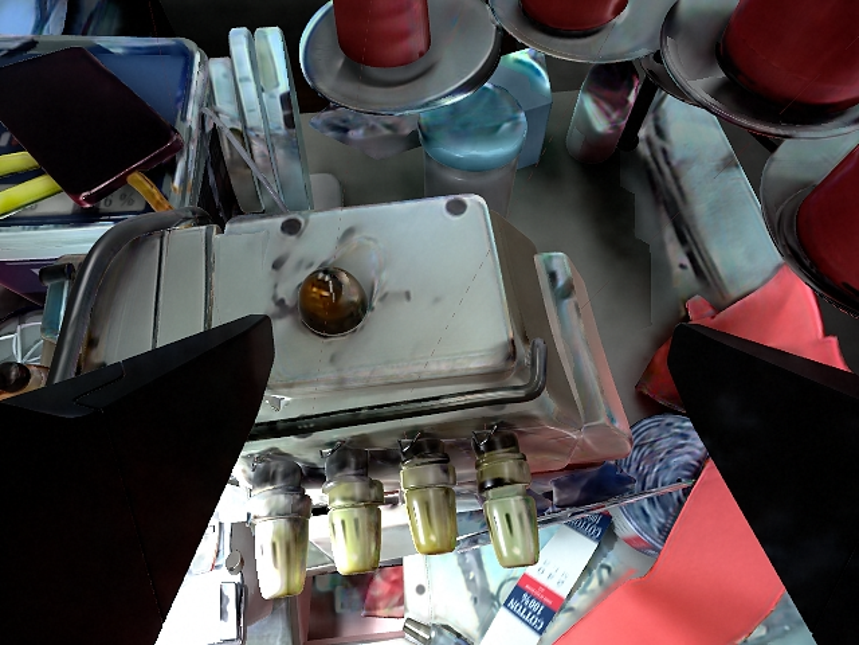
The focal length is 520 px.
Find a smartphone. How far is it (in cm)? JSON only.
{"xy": [102, 140], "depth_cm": 33.4}
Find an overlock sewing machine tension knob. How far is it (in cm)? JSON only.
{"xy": [520, 539], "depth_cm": 18.4}
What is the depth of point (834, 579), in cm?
7.3
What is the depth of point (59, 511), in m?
0.056
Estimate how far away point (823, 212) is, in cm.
24.2
